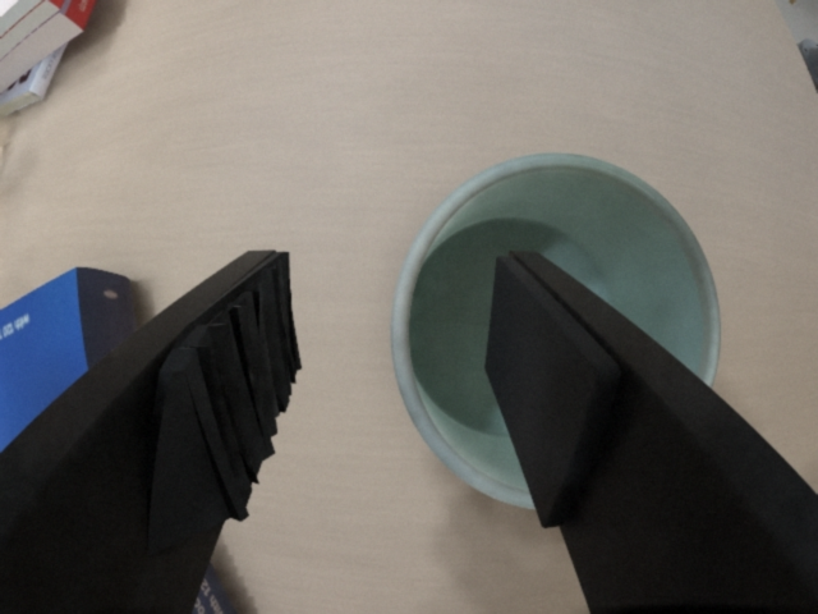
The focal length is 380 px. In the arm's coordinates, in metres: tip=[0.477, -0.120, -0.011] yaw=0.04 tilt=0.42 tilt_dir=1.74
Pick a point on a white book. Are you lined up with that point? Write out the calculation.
White book: at (37, 87)
Going straight down, the gripper lands at: (393, 315)
Gap right in the picture ≈ -0.325 m
Gap up in the picture ≈ 0.197 m
Picture right, in the arm's axes = (cos(yaw), sin(yaw)) = (cos(0.04), sin(0.04)) = (0.999, 0.040)
Picture up, in the arm's axes = (-sin(yaw), cos(yaw)) = (-0.040, 0.999)
Move = gap right * picture right + gap up * picture up = -0.325 * (0.999, 0.040) + 0.197 * (-0.040, 0.999) = (-0.333, 0.184) m
Goal = tip + move = (0.477, -0.120) + (-0.333, 0.184) = (0.144, 0.064) m
Length of the move = sqrt((-0.333)^2 + 0.184^2) = 0.380 m
Lined up (within 0.02 m)? 0.380 >= 0.02, so no
